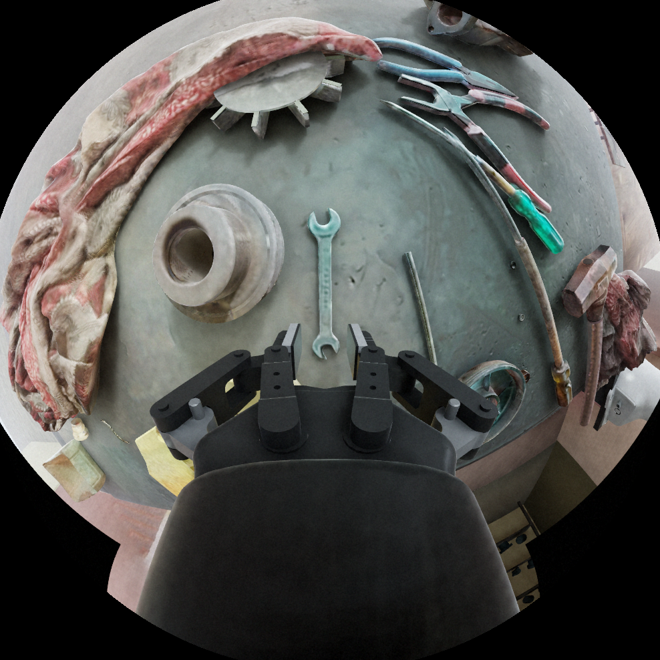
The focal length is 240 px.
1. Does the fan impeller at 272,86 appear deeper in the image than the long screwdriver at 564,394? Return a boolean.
false
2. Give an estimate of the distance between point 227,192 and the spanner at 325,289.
approximately 98 mm
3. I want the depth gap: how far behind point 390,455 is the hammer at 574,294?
approximately 95 mm
